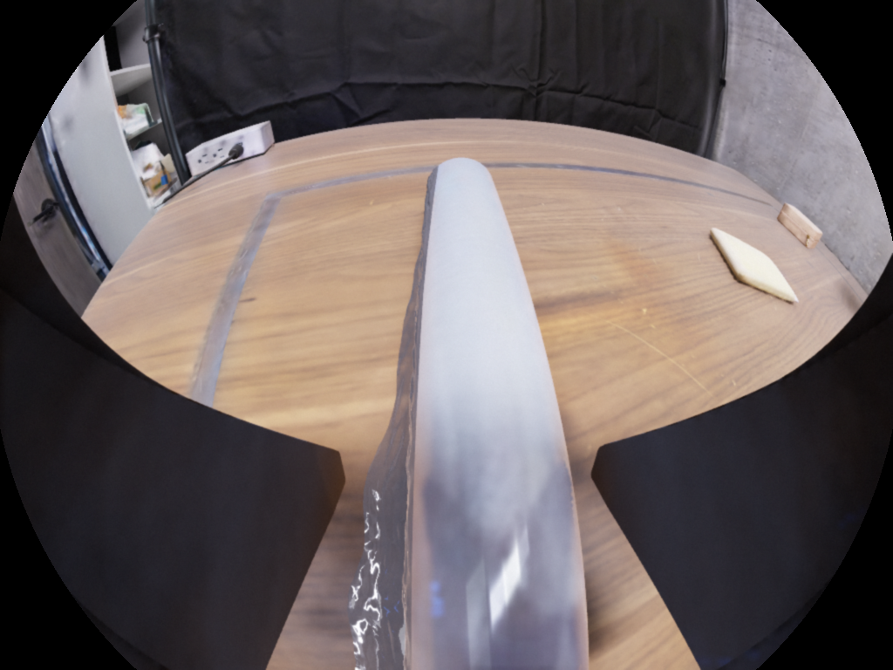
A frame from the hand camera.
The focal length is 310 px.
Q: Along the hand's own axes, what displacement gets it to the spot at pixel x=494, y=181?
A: right by 0.038 m, up by 0.120 m, forward by 0.230 m
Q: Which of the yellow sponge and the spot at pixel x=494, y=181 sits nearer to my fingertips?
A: the spot at pixel x=494, y=181
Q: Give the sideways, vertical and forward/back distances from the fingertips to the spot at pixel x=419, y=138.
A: left by 0.045 m, up by 0.210 m, forward by 0.363 m
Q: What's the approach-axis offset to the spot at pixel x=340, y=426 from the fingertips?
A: 0.034 m
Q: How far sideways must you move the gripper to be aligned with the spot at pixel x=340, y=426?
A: left by 0.049 m
